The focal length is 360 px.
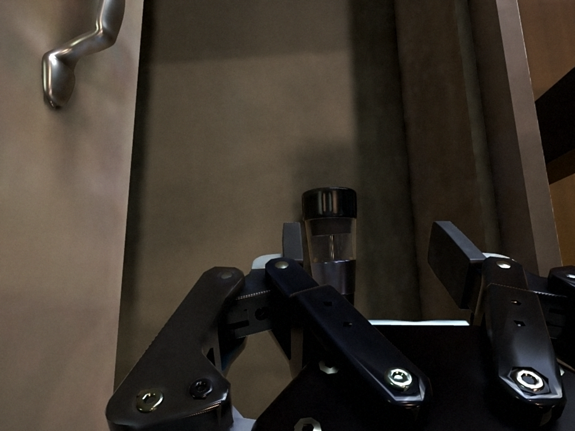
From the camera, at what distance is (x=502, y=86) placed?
0.23 m

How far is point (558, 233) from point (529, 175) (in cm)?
83.7

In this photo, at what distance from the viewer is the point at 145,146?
0.46m

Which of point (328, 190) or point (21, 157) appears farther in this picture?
point (328, 190)

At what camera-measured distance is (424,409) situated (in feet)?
0.21

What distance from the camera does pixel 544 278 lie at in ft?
0.39

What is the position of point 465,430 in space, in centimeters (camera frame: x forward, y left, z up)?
(6.6, -3.3, -4.0)

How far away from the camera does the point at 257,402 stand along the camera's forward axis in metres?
0.39

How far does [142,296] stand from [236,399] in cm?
16.1

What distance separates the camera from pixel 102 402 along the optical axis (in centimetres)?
17.3

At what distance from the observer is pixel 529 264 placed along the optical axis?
0.20 metres

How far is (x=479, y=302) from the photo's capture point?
0.11 metres

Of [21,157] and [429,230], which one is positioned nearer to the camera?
[21,157]

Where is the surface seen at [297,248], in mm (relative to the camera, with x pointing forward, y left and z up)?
(135, -4, -13)

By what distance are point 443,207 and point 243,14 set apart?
37.9cm

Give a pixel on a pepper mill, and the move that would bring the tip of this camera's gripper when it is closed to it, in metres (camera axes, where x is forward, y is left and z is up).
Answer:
(327, 219), offset (0.196, -0.005, 0.006)

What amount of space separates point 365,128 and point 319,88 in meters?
0.08

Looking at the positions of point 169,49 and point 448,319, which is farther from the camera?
point 169,49
